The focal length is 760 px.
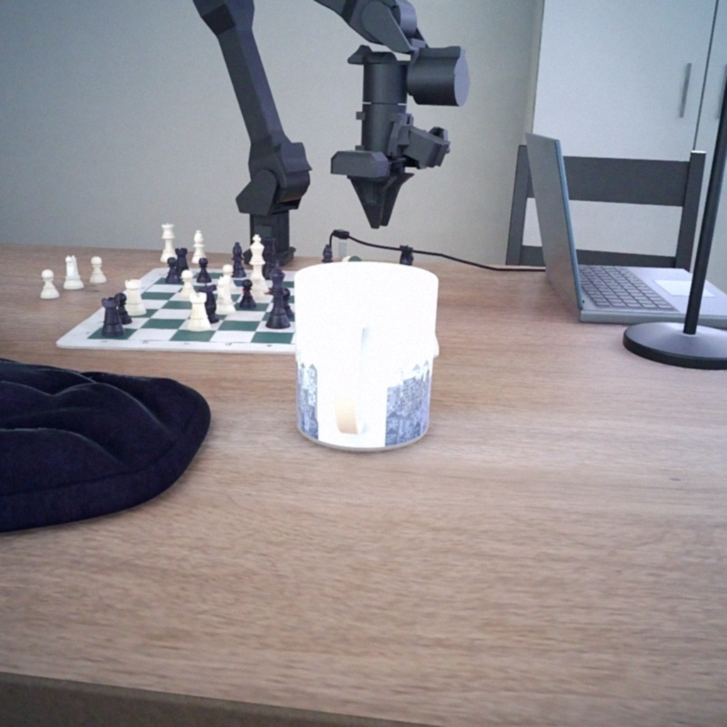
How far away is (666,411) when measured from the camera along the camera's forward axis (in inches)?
23.25

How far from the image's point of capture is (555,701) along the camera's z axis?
29.7 centimetres

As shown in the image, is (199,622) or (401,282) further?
(401,282)

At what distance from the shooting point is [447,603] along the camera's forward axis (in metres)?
0.354

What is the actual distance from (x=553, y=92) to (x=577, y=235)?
411 mm

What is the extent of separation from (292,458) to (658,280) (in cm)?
65.7

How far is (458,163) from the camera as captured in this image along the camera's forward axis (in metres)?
2.661

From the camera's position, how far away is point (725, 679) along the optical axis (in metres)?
0.312

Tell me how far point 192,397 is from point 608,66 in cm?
194.7

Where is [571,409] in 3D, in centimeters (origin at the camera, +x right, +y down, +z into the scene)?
(16.1, 3.6, 59.0)

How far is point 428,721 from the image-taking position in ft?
0.939

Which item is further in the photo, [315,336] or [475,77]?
[475,77]

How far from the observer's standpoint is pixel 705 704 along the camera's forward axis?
0.978 ft

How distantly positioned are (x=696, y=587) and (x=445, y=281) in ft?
2.230

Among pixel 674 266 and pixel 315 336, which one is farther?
pixel 674 266

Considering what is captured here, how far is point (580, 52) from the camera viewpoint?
209.1cm

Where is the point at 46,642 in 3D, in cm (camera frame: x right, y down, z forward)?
(-13.5, 11.8, 32.3)
